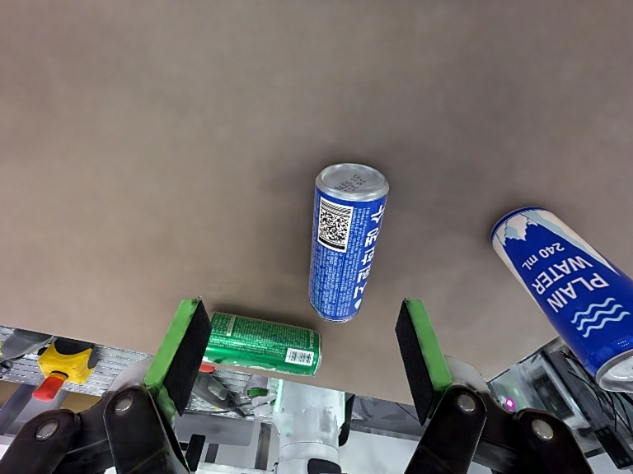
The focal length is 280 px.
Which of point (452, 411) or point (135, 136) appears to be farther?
point (135, 136)

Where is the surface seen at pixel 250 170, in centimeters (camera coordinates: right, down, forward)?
(-5.3, -5.3, 22.7)

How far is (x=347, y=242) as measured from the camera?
20.3cm

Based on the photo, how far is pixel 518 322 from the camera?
34.4 cm

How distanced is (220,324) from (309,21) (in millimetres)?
277

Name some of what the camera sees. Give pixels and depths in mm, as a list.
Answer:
- green drink can (294, 350): 309 mm
- emergency stop button (70, 353): 562 mm

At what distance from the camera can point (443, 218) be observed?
254 mm

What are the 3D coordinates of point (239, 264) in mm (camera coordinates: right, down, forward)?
(-78, 28, 289)

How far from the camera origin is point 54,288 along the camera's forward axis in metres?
0.312

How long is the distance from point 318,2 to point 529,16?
0.124 m

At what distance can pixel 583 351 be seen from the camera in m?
0.167

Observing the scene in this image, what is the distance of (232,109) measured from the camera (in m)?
0.199

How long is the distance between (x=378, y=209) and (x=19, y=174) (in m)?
0.287

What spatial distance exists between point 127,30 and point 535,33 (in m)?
0.247

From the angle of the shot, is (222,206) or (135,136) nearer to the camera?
(135,136)

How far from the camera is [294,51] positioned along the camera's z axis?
0.179 m

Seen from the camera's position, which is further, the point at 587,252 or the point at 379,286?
the point at 379,286

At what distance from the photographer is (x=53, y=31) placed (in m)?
0.173
